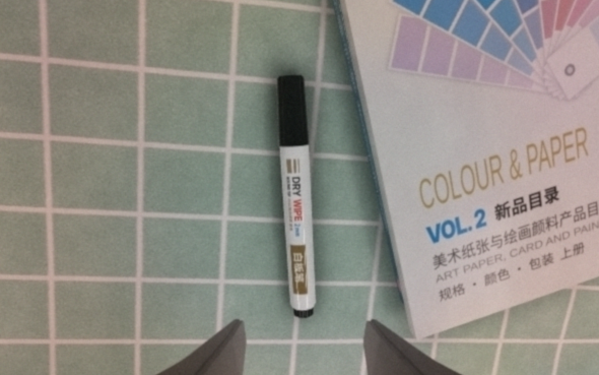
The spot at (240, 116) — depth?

around 212 mm

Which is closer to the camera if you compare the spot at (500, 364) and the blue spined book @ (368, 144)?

the blue spined book @ (368, 144)

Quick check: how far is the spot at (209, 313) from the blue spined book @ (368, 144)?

around 136 mm

